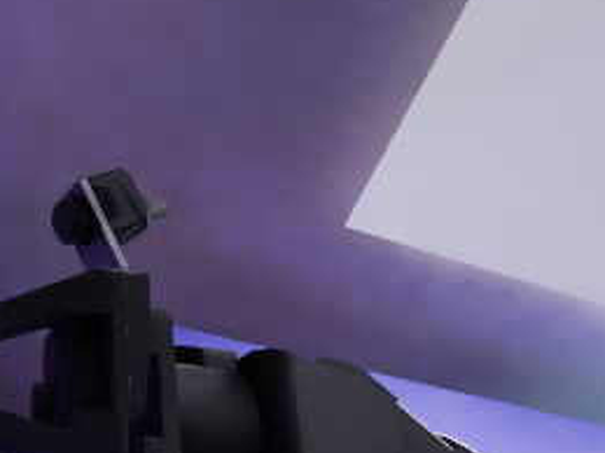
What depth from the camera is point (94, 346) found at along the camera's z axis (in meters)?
0.306

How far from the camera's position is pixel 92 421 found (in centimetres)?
28.9

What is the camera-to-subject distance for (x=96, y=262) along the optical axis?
0.397 meters

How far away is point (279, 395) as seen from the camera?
37.4 cm

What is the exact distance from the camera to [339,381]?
38.9 centimetres
